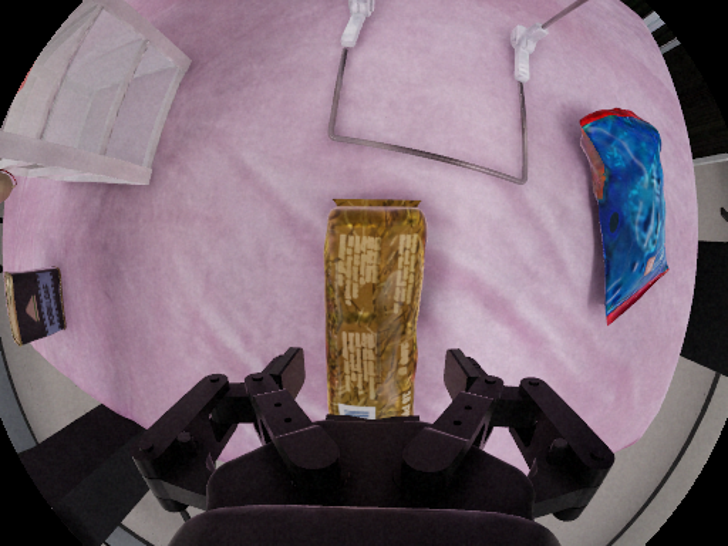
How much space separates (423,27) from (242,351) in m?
0.312

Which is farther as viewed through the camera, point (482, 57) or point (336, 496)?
point (482, 57)

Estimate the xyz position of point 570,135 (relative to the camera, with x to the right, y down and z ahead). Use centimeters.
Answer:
(17.9, -11.9, 16.4)

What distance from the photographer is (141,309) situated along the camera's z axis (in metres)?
0.196

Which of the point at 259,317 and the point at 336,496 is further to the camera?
the point at 259,317

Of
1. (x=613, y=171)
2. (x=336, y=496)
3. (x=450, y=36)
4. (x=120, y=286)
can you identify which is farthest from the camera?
(x=120, y=286)

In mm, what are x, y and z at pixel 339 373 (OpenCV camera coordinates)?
(-14, 55, 140)

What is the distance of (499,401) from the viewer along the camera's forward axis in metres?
0.089

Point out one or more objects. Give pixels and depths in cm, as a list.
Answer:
- blue snack bag (641, 255): 12.8 cm
- gold biscuit packet (364, 250): 13.2 cm
- luncheon meat can (61, 303): 20.1 cm
- metal wire stand (529, 37): 13.1 cm

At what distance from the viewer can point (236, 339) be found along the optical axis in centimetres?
19.3

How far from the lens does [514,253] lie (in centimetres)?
17.7

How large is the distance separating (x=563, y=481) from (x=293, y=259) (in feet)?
0.615

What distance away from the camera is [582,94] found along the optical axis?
0.514 ft

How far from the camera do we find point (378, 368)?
5.43 inches

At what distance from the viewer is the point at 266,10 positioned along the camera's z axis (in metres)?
0.160

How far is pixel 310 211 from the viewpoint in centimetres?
18.0

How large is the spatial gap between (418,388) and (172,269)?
22.4 centimetres

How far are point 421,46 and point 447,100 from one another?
0.058 meters
